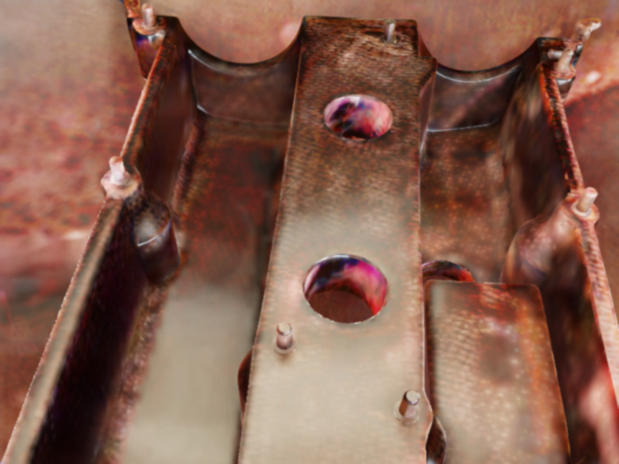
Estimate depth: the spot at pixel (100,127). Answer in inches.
14.4 in

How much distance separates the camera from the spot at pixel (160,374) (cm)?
26.6 cm

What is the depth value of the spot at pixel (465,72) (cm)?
34.1 cm

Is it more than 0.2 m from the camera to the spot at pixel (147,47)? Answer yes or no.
Yes

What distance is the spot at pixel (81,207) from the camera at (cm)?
36.1 cm

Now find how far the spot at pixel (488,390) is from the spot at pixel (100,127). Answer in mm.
247 mm

